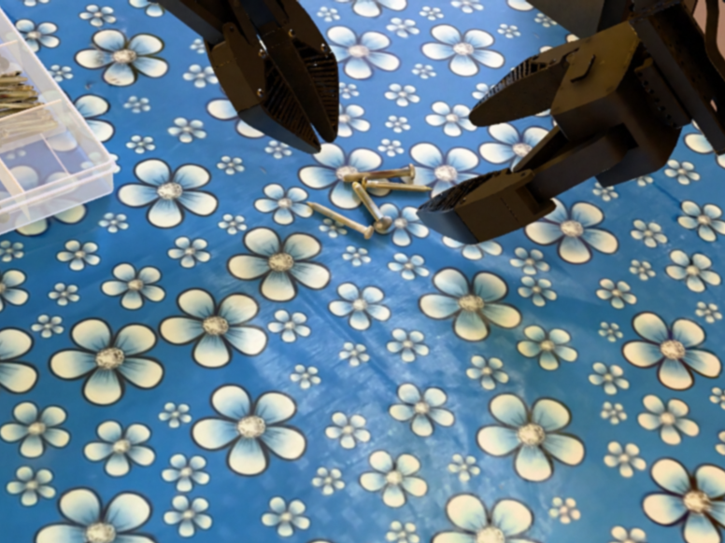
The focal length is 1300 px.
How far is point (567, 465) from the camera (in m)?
0.74
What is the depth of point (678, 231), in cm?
88.2
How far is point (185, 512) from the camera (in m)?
0.69
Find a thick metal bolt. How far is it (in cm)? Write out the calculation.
Position in the image: (392, 174)
Endpoints: (347, 173), (415, 171)
Apparent span = √((415 − 347)² + (173 − 171)²) = 68 px
Actual span ≈ 4.5 cm
Depth = focal length × actual span / apparent span = 1300 × 4.5 / 68 = 86.0 cm
